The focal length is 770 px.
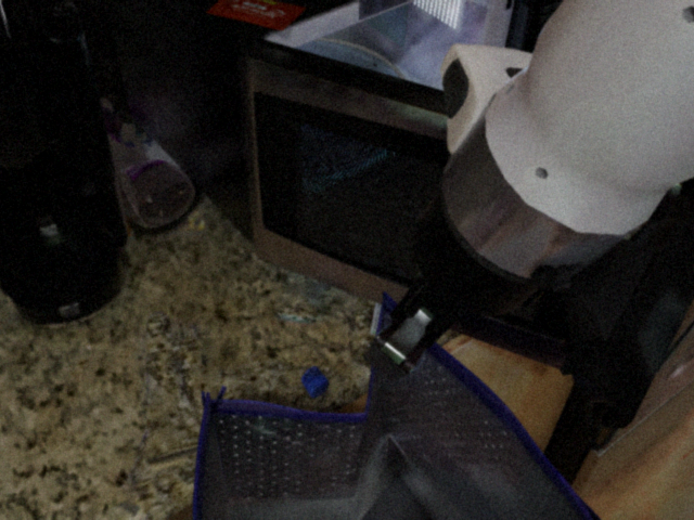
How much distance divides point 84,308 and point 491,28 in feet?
1.84

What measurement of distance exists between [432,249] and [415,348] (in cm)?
6.1

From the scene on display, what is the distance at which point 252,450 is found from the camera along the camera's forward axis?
0.64 metres

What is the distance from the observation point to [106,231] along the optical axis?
0.89 m

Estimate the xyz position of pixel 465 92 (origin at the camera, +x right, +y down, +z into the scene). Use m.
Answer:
(0.057, -0.081, 0.373)

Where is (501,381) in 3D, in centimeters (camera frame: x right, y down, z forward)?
(22.6, 17.8, 112.9)

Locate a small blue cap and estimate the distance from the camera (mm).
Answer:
(316,376), 764 mm

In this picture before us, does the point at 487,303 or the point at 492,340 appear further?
the point at 492,340

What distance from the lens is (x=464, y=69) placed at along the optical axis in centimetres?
37.9

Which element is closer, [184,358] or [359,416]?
[359,416]

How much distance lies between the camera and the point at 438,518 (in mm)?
874

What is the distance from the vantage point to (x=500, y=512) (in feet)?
2.24

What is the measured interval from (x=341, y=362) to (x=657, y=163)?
0.55 meters

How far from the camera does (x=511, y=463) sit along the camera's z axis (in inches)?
24.20

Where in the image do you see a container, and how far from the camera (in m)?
(161, 184), 0.899 m

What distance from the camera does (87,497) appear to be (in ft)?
2.29

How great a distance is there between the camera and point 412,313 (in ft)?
1.38

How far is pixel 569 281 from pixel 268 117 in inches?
16.64

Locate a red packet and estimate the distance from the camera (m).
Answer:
(279, 11), 0.703 m

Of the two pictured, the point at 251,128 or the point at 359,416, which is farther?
the point at 251,128
